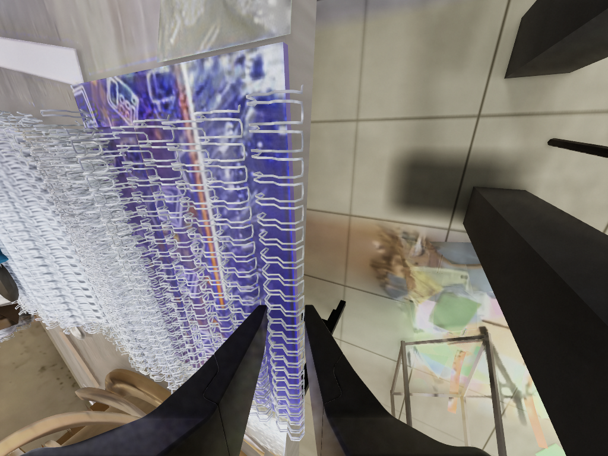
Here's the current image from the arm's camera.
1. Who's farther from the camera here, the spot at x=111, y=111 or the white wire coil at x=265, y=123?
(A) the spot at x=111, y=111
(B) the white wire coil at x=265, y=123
A
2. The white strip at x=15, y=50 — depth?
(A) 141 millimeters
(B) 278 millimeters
A
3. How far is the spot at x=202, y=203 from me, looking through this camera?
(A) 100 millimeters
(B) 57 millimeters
A
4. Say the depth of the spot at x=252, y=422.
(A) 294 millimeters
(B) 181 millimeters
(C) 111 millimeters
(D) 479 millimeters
B
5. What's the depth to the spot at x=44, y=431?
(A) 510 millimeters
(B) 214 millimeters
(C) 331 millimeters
B
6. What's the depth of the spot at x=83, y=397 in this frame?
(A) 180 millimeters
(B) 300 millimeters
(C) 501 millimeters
B
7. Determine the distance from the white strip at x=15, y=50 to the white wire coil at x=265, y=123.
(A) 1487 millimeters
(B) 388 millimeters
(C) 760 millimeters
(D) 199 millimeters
D
